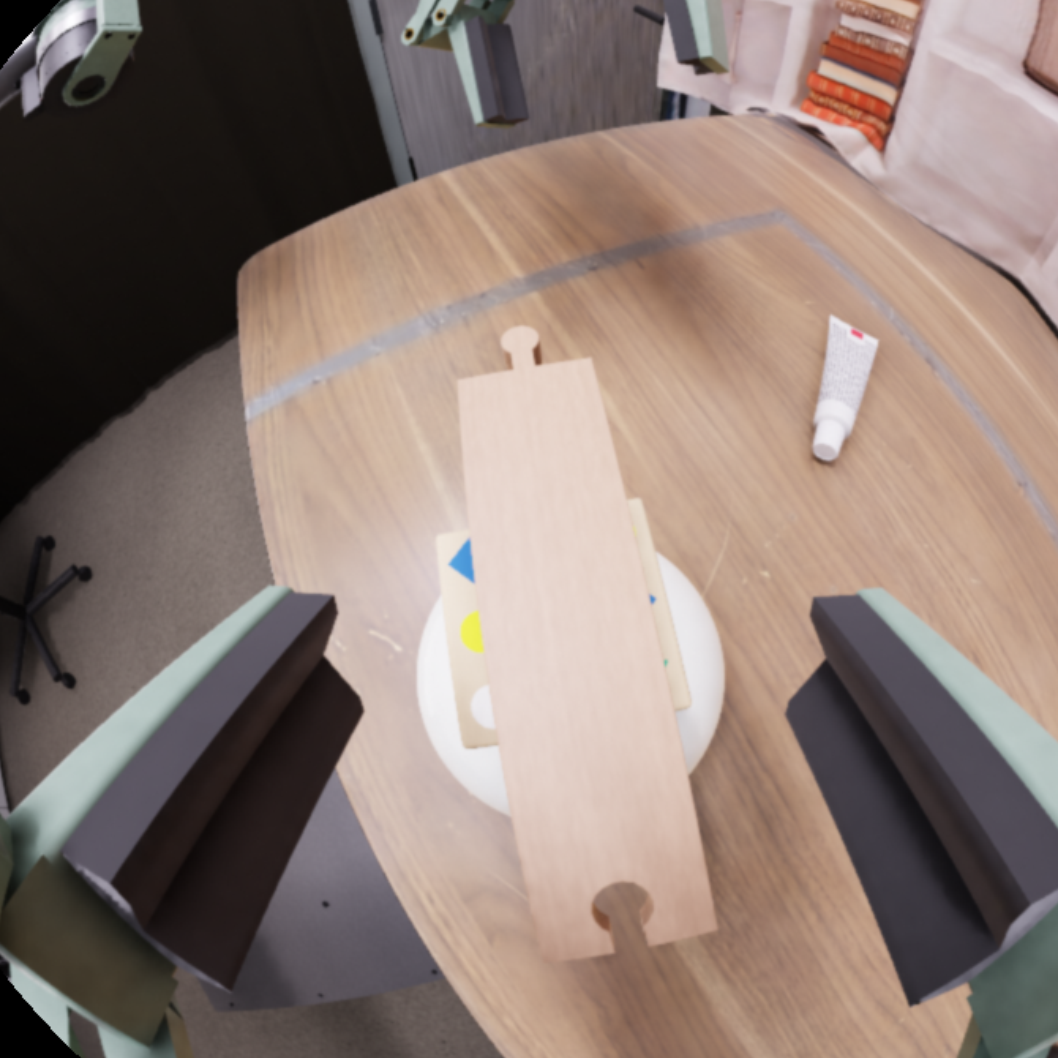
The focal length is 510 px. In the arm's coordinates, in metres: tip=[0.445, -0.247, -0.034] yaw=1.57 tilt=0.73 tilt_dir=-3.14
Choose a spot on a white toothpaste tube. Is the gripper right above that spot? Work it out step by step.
White toothpaste tube: pixel (855, 348)
Going straight down, the gripper lands at: (577, 660)
Error right in the picture ≈ 0.180 m
Error up in the picture ≈ 0.204 m
Picture right, in the arm's axes = (cos(yaw), sin(yaw)) = (cos(1.57), sin(1.57)) = (0.001, 1.000)
Picture up, in the arm's axes = (-sin(yaw), cos(yaw)) = (-1.000, 0.001)
Move = error right * picture right + error up * picture up = 0.180 * (0.001, 1.000) + 0.204 * (-1.000, 0.001) = (-0.204, 0.180) m
Goal = tip + move = (0.445, -0.247) + (-0.204, 0.180) = (0.241, -0.067) m
Length of the move = sqrt((-0.204)^2 + 0.180^2) = 0.272 m
Lined up (within 0.02 m)? 0.272 >= 0.02, so no
